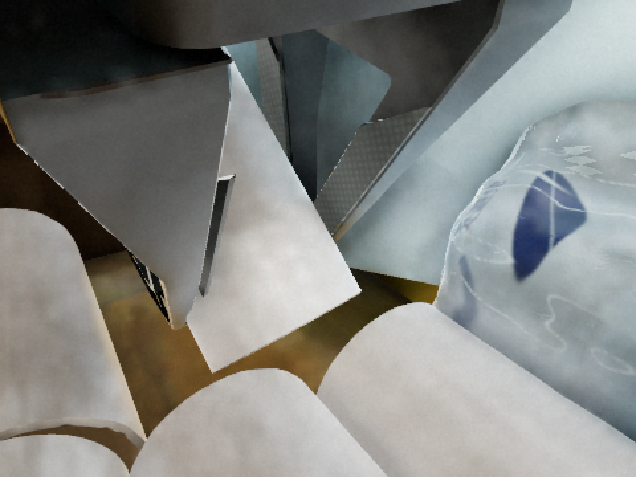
Prompt: depth from camera for point (634, 92)
(in mm)
Response: 112

Prompt: depth from camera for point (39, 357)
(in mm)
Response: 96

Prompt: depth from camera for point (98, 253)
(in mm)
Response: 207

